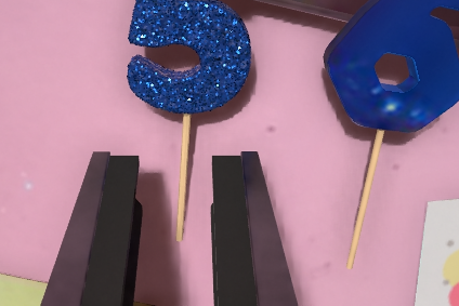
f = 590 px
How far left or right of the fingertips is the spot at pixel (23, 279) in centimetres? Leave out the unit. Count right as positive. -5.0
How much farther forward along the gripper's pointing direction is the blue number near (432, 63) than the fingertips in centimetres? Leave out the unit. 1.8
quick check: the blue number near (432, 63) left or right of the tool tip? right
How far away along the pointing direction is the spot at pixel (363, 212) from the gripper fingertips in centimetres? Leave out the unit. 1.2
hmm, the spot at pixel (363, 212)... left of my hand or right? right
